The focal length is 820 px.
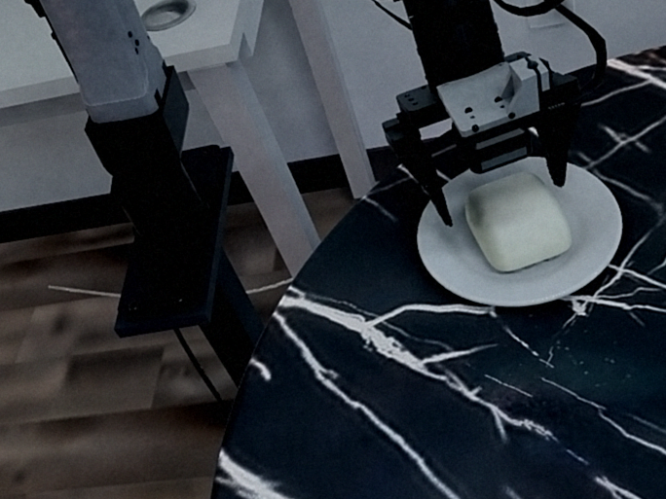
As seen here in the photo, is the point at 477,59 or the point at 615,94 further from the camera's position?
the point at 615,94

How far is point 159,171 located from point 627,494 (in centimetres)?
39.8

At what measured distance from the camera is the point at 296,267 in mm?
1186

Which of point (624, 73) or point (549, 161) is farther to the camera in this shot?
point (624, 73)

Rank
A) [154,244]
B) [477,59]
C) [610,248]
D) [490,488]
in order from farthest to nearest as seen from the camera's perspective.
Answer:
[154,244] > [610,248] > [477,59] > [490,488]

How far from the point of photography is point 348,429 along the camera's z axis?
1.864 feet

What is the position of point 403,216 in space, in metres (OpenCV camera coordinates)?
(0.060, -0.028, 0.690)

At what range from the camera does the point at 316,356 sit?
2.022ft

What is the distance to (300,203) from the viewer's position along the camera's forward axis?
3.686ft

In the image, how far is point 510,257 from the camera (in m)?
0.601

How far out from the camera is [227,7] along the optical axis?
0.936 meters

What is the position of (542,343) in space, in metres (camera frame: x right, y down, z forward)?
(0.146, 0.065, 0.572)

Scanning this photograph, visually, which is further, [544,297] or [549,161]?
[549,161]

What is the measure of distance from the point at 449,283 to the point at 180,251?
0.238 metres

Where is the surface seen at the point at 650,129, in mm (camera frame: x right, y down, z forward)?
(267, -101, 681)

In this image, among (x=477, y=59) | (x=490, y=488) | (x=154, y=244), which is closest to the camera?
(x=490, y=488)

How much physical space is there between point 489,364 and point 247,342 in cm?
32.2

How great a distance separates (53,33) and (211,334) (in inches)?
13.56

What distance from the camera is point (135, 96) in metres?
0.595

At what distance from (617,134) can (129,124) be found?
0.402 metres

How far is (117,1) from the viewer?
556 millimetres

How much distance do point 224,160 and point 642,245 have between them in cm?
39.1

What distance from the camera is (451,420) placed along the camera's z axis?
55.2 centimetres
